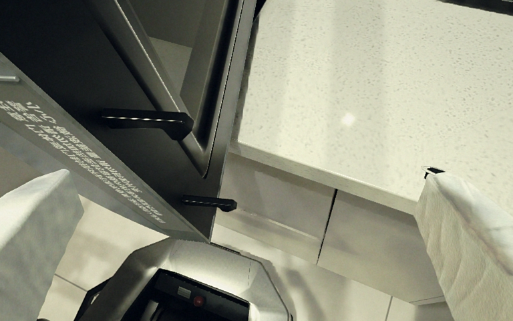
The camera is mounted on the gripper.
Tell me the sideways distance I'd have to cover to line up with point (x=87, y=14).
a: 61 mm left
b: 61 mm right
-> a
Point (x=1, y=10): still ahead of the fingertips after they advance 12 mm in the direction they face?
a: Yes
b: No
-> a
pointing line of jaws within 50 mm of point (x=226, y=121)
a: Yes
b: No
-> b
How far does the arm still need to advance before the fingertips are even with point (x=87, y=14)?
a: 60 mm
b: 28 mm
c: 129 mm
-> a
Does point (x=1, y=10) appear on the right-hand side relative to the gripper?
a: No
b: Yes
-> a
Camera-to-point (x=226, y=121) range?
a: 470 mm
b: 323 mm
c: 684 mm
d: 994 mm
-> b
